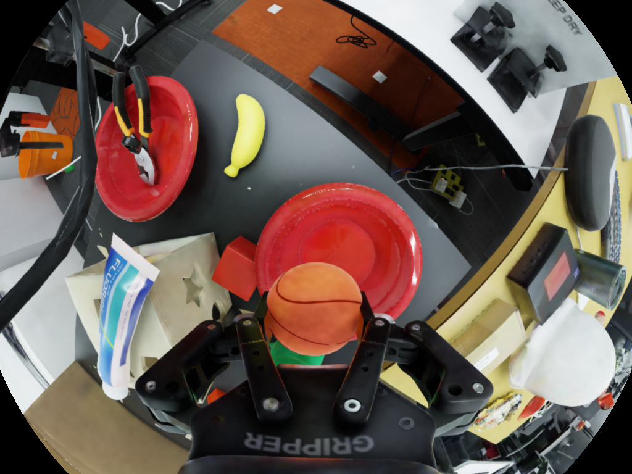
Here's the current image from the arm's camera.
* **camera depth of the black box seen at [545, 260]:** 8.3 in
* **the black clamp seen at [521, 75] observed depth:** 9.0 in
* **the orange basketball toy seen at [317, 299] vs the pliers seen at [141, 91] closest:** The orange basketball toy
* **the spot at pixel [396, 99] distance from lens:** 34.8 in
* **more remote of the spot at pixel [460, 338] and the toothpaste tube seen at [118, 303]:** The spot at pixel [460, 338]
